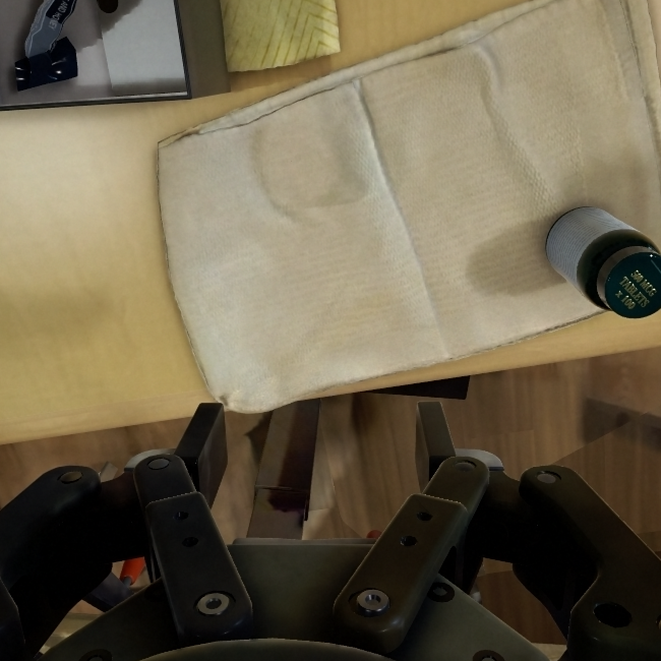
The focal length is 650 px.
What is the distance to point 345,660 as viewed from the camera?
0.069 m

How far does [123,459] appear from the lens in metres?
1.454

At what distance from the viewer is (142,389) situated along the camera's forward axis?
0.519 m

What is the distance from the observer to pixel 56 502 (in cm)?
14.0

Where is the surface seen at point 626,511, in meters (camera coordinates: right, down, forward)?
(0.682, 0.415, 1.465)

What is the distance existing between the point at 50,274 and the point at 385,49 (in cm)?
28.7

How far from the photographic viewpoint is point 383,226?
0.458 m

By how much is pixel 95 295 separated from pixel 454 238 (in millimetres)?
268

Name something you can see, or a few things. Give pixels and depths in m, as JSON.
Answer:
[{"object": "snack bar", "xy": [41, 53], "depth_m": 0.396}, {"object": "bottle", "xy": [569, 250], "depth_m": 0.408}, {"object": "beige cloth", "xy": [513, 112], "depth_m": 0.427}]

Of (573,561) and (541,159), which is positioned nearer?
(573,561)

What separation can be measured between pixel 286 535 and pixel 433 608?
2.629ft

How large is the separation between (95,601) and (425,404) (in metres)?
0.544

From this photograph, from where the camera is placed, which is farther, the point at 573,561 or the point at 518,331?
the point at 518,331

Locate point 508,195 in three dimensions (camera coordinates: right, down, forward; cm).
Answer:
(12.3, -9.3, 44.7)

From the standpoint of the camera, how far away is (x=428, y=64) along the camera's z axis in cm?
41.7

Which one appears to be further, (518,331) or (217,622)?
(518,331)

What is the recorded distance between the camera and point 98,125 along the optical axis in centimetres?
44.7

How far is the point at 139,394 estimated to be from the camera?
520mm
